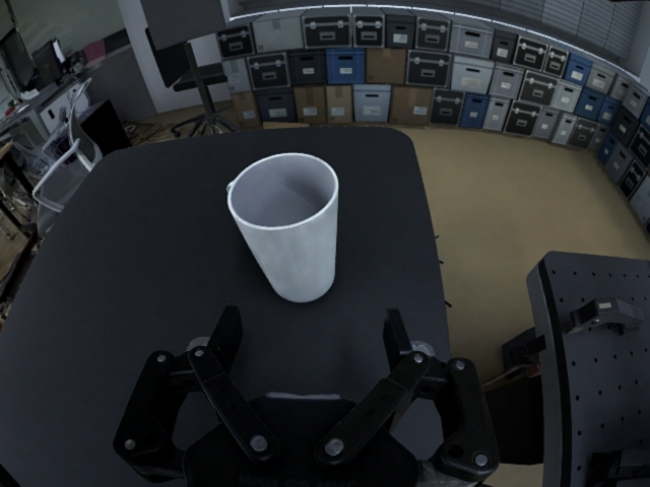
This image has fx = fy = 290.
Q: Report the depth value at the surface at [262, 288].
A: From the viewpoint of this photo, the surface at [262, 288] is 30.2 cm away.
Q: From where this photo was taken, how far away is the white mug at [272, 204]?
A: The white mug at [272, 204] has a depth from the camera of 26.8 cm.
Q: Where along the depth axis is the surface at [458, 485], counting from the camera?
A: The camera's distance to the surface at [458, 485] comes out to 7.1 cm.
Q: For the surface at [308, 250] and the surface at [54, 304], whose distance to the camera is larger?
A: Between the surface at [308, 250] and the surface at [54, 304], the greater distance from the camera belongs to the surface at [54, 304].
Q: distance camera the surface at [593, 270]
A: The surface at [593, 270] sits 21.4 cm from the camera.
